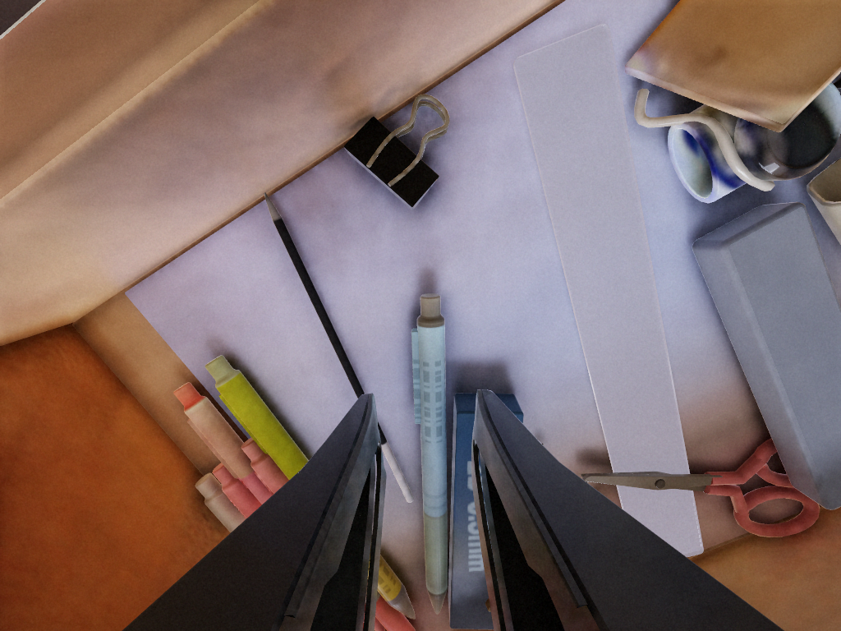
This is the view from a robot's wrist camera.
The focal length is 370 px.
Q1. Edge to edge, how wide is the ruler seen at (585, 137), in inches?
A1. 1.1 in.

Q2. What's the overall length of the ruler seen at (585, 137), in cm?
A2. 15.2 cm.

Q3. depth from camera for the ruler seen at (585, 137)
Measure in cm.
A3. 11.5 cm.

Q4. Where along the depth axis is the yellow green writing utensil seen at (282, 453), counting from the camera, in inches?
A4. 5.5 in.

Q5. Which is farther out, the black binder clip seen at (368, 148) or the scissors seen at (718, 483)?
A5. The scissors.

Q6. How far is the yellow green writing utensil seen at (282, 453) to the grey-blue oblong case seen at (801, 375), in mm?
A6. 176 mm.

